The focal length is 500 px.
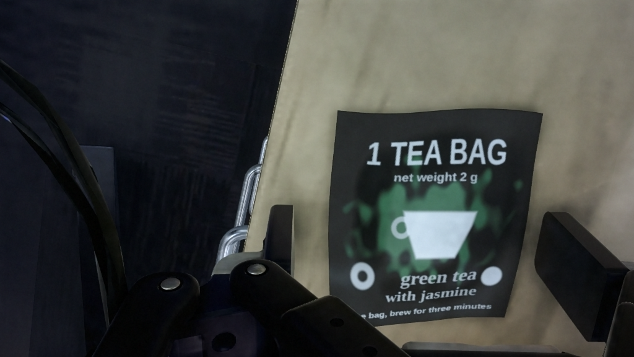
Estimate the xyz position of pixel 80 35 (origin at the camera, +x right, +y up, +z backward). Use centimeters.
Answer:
(-46.8, 28.3, -99.2)

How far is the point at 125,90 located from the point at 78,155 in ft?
3.27

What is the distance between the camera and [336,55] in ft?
0.49

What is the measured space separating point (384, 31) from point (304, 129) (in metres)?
0.04

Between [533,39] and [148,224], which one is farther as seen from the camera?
[148,224]

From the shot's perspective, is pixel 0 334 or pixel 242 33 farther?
pixel 0 334

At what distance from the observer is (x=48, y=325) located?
1.17 m

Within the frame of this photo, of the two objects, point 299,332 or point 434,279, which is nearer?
point 299,332

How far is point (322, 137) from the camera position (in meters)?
0.16

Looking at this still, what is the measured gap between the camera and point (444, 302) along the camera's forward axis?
17.1 cm

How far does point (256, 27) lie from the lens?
38.83 inches

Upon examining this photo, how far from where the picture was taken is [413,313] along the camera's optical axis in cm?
17.3

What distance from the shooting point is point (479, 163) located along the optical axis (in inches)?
6.15

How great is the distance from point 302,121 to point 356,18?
34 millimetres

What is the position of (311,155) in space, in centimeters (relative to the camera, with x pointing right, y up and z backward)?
(-0.2, 0.7, -15.9)

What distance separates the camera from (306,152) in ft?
0.52

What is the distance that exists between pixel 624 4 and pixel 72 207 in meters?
1.14
